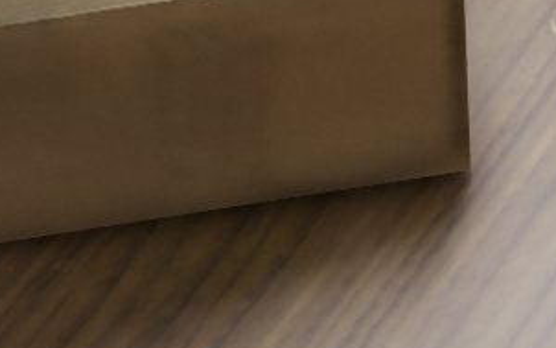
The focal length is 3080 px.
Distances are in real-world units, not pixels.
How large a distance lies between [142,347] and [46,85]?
0.242 feet

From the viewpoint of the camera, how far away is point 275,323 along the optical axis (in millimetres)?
803

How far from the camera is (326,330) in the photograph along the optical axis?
2.626ft

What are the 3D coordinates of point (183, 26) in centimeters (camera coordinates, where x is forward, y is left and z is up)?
(77.4, 2.4, 3.7)

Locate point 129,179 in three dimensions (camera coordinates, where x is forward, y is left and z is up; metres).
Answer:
(0.814, 0.039, -0.001)

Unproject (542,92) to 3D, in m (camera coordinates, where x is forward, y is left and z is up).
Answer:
(0.849, -0.073, 0.022)

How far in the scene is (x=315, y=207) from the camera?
2.716ft

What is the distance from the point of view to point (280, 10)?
0.77 meters

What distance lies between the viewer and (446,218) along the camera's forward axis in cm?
82.2

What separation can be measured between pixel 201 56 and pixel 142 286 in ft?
0.23

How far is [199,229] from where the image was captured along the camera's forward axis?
826mm

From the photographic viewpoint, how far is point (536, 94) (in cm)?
84.8

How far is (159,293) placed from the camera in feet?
2.67

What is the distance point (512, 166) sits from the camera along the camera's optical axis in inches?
32.76
